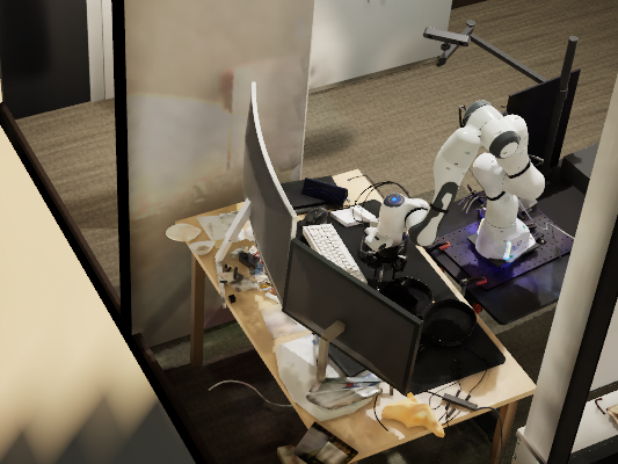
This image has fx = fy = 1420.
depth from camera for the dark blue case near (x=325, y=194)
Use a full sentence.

Seen from the camera, the dark blue case near (x=325, y=194) lies at a depth of 17.1 feet.

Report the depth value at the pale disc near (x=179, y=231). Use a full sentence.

From the viewpoint of this photo, the pale disc near (x=179, y=231) is 16.7 feet away.

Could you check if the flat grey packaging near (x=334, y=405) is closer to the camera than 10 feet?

No.

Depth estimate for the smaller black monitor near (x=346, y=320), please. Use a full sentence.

The smaller black monitor near (x=346, y=320) lies at roughly 14.5 feet from the camera.

